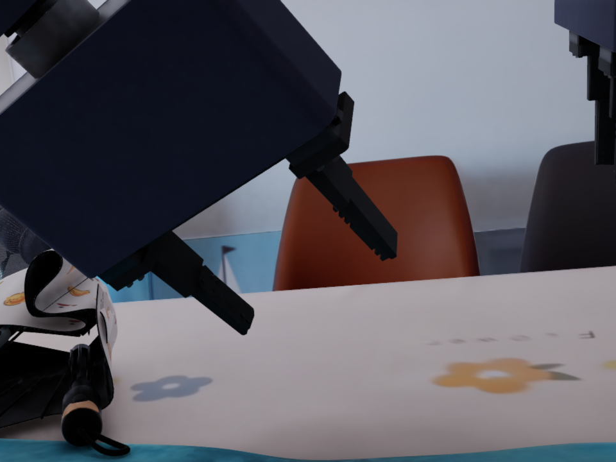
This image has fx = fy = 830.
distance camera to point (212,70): 30.4 centimetres
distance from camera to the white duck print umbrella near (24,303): 73.9 centimetres
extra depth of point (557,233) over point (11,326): 77.6 centimetres
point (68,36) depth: 31.2 centimetres
